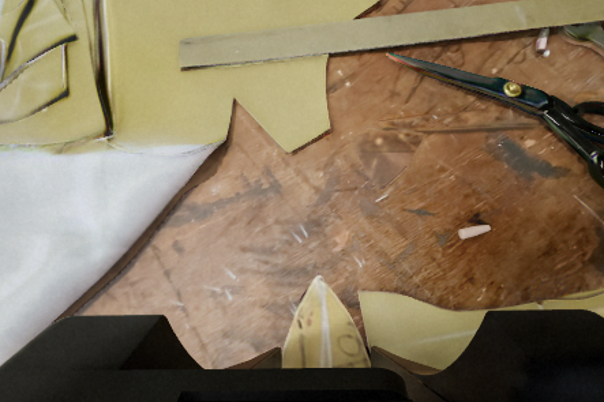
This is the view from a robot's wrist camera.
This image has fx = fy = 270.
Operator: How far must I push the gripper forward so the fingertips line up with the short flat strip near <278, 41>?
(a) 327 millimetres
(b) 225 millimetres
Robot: (b) 225 millimetres
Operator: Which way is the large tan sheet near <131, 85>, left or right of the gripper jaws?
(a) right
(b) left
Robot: (b) left
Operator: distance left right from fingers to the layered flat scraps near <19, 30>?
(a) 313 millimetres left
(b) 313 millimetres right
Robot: (a) 313 millimetres left
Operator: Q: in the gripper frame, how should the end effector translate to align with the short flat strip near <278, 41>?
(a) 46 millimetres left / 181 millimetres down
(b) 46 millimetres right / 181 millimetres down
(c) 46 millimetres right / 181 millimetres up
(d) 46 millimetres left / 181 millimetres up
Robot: (d) 46 millimetres left / 181 millimetres up
